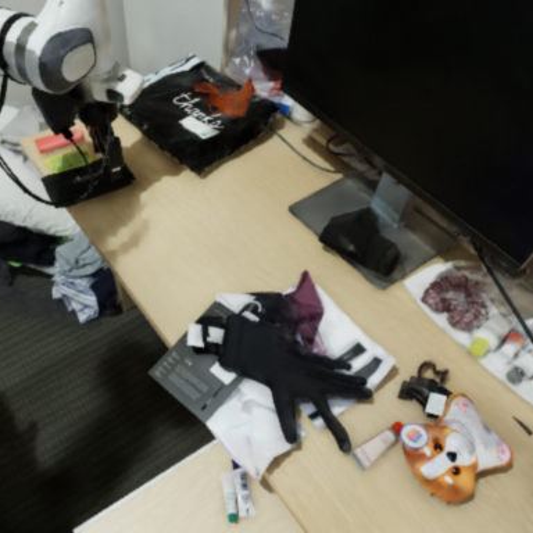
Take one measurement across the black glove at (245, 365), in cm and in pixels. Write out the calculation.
Real span ≈ 22.8 cm
Edges: (187, 335), (330, 409)
Span in pixels = sqrt((330 - 187)^2 + (409 - 335)^2) = 161 px
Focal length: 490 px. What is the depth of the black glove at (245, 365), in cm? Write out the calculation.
Distance = focal length * real span / span in pixels = 490 * 22.8 / 161 = 69.4 cm
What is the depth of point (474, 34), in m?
0.60
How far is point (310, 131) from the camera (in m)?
1.13
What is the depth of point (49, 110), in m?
0.82
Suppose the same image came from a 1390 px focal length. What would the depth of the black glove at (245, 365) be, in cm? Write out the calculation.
Distance = focal length * real span / span in pixels = 1390 * 22.8 / 161 = 196.8 cm
